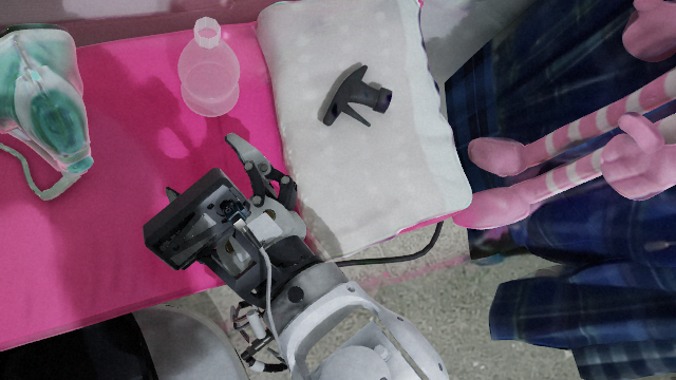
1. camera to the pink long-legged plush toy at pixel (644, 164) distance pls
~467 mm
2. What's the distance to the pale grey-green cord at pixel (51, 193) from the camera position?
~535 mm
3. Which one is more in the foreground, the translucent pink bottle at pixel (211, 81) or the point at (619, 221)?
the translucent pink bottle at pixel (211, 81)
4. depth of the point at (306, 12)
~619 mm
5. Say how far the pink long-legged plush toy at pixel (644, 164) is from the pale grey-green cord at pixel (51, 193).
~591 mm
